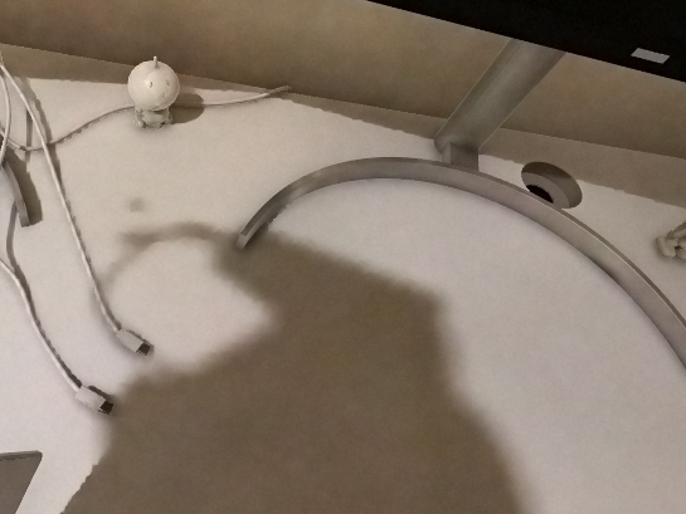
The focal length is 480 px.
<question>Need the farther of pixel (551, 297) and pixel (348, 295) from the camera. Use a full sentence.</question>
<answer>From the camera's viewpoint, the farther of pixel (551, 297) and pixel (348, 295) is pixel (551, 297).</answer>
<question>Find which of the white cable at (130, 339) and pixel (43, 47) lies farther from the camera. Use a full sentence.</question>
<answer>Of the pair the white cable at (130, 339) and pixel (43, 47), the one farther out is pixel (43, 47).</answer>
<question>Of pixel (428, 152) and pixel (95, 307), which has the smaller depth? Use a full sentence.</question>
<answer>Of pixel (428, 152) and pixel (95, 307), the shallower in depth is pixel (95, 307).</answer>
<question>Find the distance between pixel (478, 89) and the camera. Use a full sentence.</question>
<answer>From the viewpoint of this photo, pixel (478, 89) is 20.8 inches away.</answer>
<question>Along the viewing direction, how far away is pixel (28, 177)? Use a full sentence.</question>
<answer>The depth of pixel (28, 177) is 14.3 inches.</answer>
<question>Next, the distance between the white cable at (130, 339) and pixel (478, 89). Use a full sentence.</question>
<answer>Measured point to point, the white cable at (130, 339) and pixel (478, 89) are 15.8 inches apart.</answer>
<question>Q: distance between pixel (428, 152) and pixel (348, 295)? Use a full sentence.</question>
<answer>Pixel (428, 152) and pixel (348, 295) are 8.7 inches apart.</answer>
<question>Let me check the distance from pixel (28, 177) to pixel (43, 47). Use a full sentence.</question>
<answer>The real-world distance between pixel (28, 177) and pixel (43, 47) is approximately 8.4 inches.</answer>
